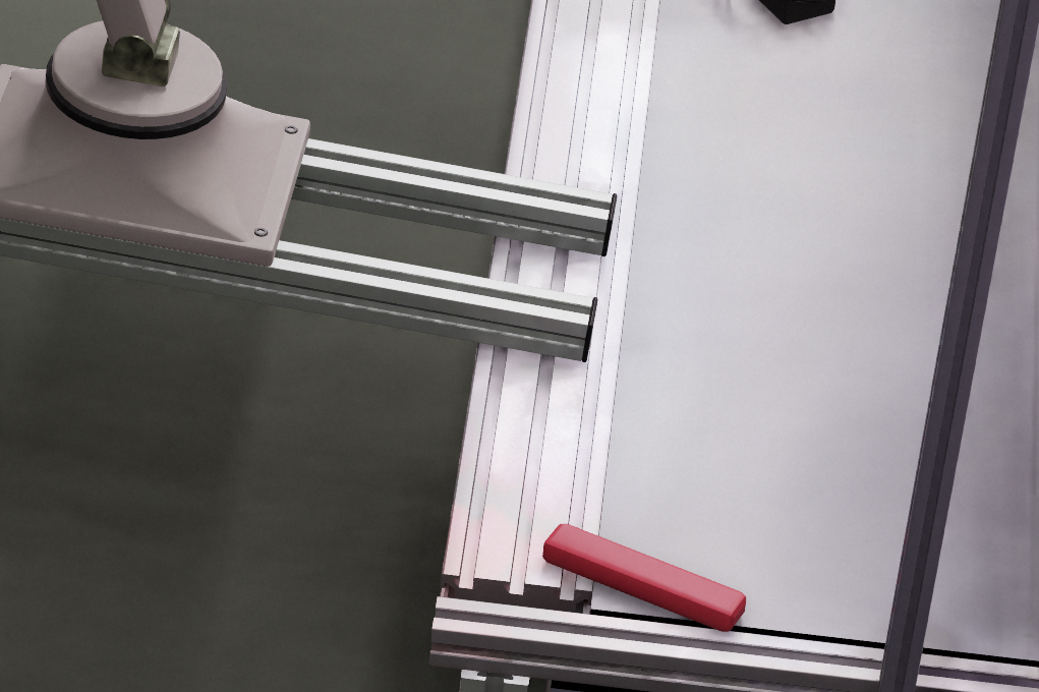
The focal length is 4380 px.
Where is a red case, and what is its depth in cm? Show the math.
Position in the image: (657, 582)
Opposite edges: (546, 538), (741, 615)
Size in pixels = √((741 − 546)² + (615 − 538)²) = 210 px
Real size ≈ 12.7 cm
Depth = focal length × real size ÷ size in pixels = 4380 × 12.7 ÷ 210 = 264.9 cm
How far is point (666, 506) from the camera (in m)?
2.648
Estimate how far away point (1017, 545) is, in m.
2.651
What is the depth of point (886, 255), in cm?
286.9
